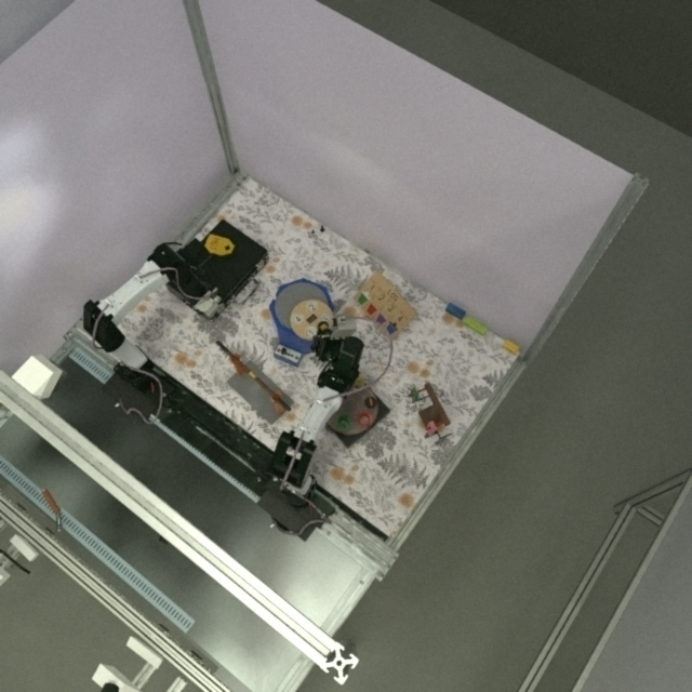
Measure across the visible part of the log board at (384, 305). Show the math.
Physical size ≈ 19.6 cm
Endpoints: (363, 284), (405, 326)
Apparent size = sqrt((405 - 363)^2 + (326 - 284)^2) = 59 px
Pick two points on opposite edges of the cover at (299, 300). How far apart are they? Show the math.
Physical size ≈ 15.8 cm
Endpoints: (276, 317), (318, 288)
Apparent size = sqrt((318 - 276)^2 + (317 - 288)^2) = 51 px
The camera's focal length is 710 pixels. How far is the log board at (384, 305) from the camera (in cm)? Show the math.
Distance = focal length * physical size / apparent size = 710 * 19.6 / 59 = 235.9 cm
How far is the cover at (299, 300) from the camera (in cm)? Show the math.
Distance = focal length * physical size / apparent size = 710 * 15.8 / 51 = 220.0 cm
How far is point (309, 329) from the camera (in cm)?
211.0
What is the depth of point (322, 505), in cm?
205.4
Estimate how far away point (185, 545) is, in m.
1.069
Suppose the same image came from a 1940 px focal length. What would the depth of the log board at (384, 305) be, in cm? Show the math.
Distance = focal length * physical size / apparent size = 1940 * 19.6 / 59 = 644.5 cm
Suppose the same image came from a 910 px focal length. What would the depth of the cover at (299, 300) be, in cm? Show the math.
Distance = focal length * physical size / apparent size = 910 * 15.8 / 51 = 281.9 cm
